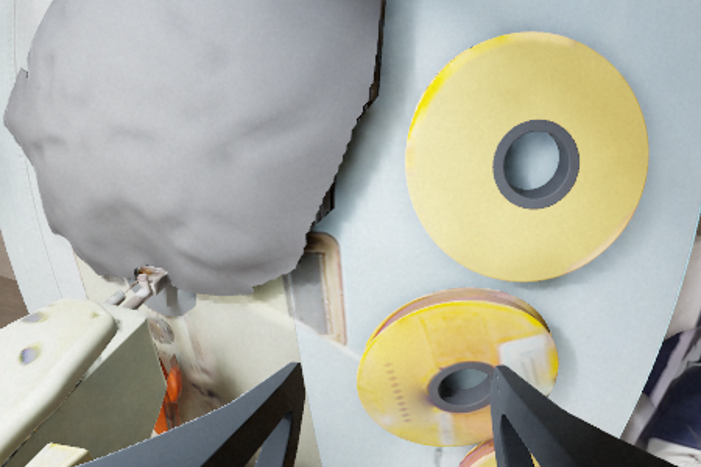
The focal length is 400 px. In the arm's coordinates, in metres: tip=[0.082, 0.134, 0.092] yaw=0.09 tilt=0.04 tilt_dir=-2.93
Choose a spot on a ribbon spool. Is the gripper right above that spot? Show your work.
Ribbon spool: pixel (517, 89)
Spot straight below the gripper: (409, 240)
Error right in the image ≈ 0.047 m
Error up in the image ≈ 0.079 m
Image right, in the arm's axes = (cos(yaw), sin(yaw)) = (cos(0.09), sin(0.09)) = (0.996, 0.090)
Image up, in the arm's axes = (-sin(yaw), cos(yaw)) = (-0.090, 0.996)
Move = error right × image right + error up × image up = 0.047 × (0.996, 0.090) + 0.079 × (-0.090, 0.996) = (0.040, 0.083) m
Goal = tip + move = (0.082, 0.134) + (0.040, 0.083) = (0.122, 0.217) m
Length of the move = √(0.040² + 0.083²) = 0.092 m
Lined up (within 0.02 m)? 0.092 ≥ 0.02, so no
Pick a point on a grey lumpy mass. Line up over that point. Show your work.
Grey lumpy mass: pixel (139, 134)
Spot straight below the gripper: (409, 240)
Error right in the image ≈ -0.134 m
Error up in the image ≈ 0.061 m
Image right, in the arm's axes = (cos(yaw), sin(yaw)) = (cos(0.09), sin(0.09)) = (0.996, 0.090)
Image up, in the arm's axes = (-sin(yaw), cos(yaw)) = (-0.090, 0.996)
Move = error right × image right + error up × image up = -0.134 × (0.996, 0.090) + 0.061 × (-0.090, 0.996) = (-0.139, 0.049) m
Goal = tip + move = (0.082, 0.134) + (-0.139, 0.049) = (-0.057, 0.183) m
Length of the move = √((-0.139)² + 0.049²) = 0.147 m
Lined up before moving (within 0.02 m)? 0.147 ≥ 0.02, so no
